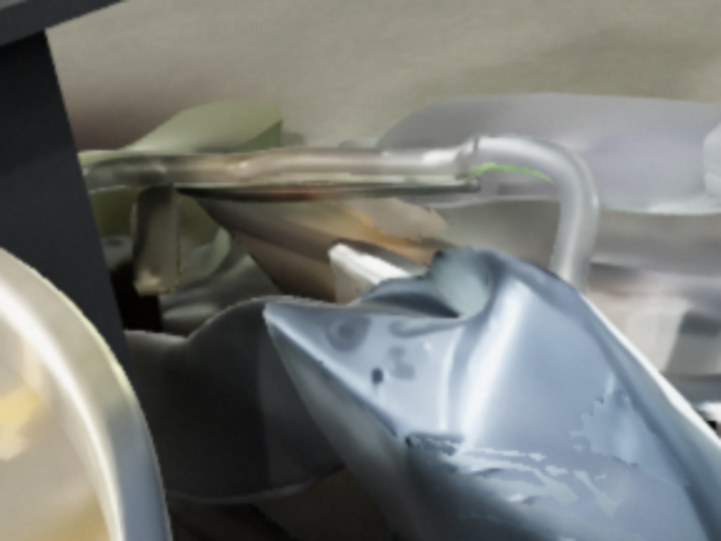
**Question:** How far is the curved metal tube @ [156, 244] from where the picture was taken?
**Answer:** 0.92 metres

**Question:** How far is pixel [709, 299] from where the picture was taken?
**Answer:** 1.01 metres

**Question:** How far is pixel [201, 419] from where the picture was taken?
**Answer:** 0.71 metres

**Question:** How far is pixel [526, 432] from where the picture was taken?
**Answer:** 0.57 metres

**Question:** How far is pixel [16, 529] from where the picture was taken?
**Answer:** 0.24 metres

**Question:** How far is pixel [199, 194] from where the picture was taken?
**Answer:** 0.96 metres

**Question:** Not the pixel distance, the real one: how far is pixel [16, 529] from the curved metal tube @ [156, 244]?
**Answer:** 0.69 metres

